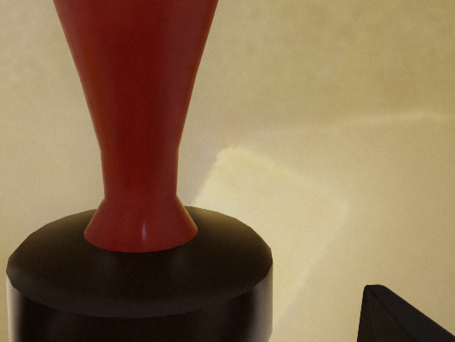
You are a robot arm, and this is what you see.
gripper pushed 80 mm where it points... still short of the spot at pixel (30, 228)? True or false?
false

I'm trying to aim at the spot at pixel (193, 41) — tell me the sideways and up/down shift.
About 4 mm right and 42 mm up.

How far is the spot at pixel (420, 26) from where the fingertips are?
About 67 mm.

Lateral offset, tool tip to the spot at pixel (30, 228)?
30 mm left.

